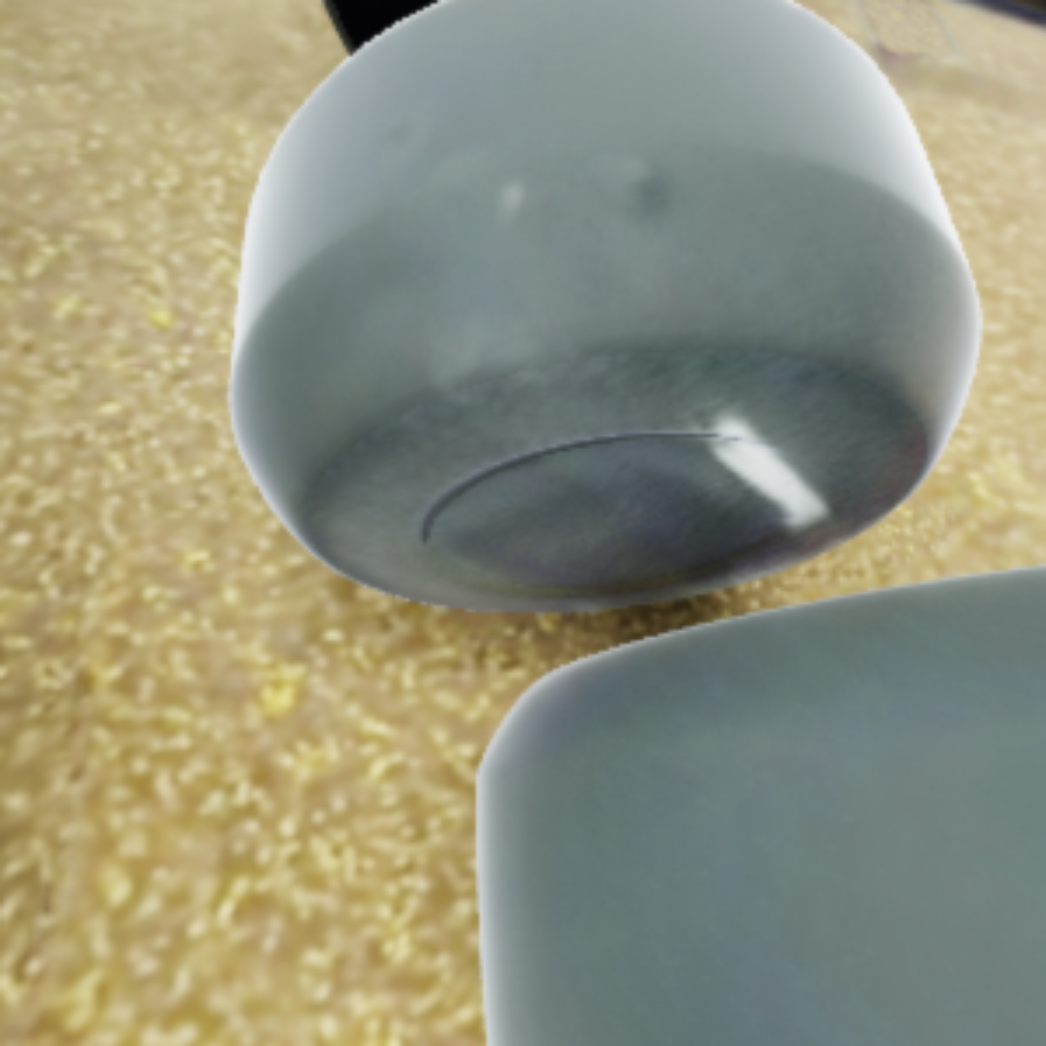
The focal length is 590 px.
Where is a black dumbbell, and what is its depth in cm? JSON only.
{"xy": [753, 355], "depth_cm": 7.6}
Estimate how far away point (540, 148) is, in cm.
6.7
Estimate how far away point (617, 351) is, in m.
0.073
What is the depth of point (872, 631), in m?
0.063
